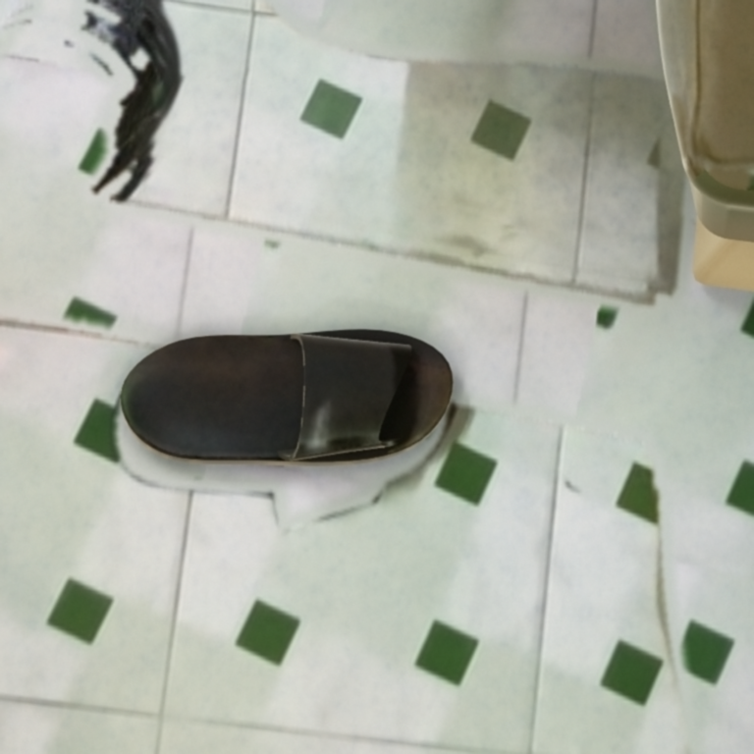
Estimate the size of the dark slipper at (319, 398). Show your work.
Physical size ≈ 28.6 cm
Opposite edges: (120, 407), (452, 392)
Size in pixels = √((452 − 120)² + (407 − 392)²) = 332 px
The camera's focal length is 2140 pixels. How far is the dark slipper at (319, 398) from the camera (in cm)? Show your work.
Distance = focal length × physical size ÷ size in pixels = 2140 × 28.6 ÷ 332 = 184.3 cm
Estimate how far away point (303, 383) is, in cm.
185.2
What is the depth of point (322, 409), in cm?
180.6
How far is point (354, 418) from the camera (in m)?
1.813
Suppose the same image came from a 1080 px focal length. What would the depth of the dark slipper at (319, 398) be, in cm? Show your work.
Distance = focal length × physical size ÷ size in pixels = 1080 × 28.6 ÷ 332 = 93.0 cm
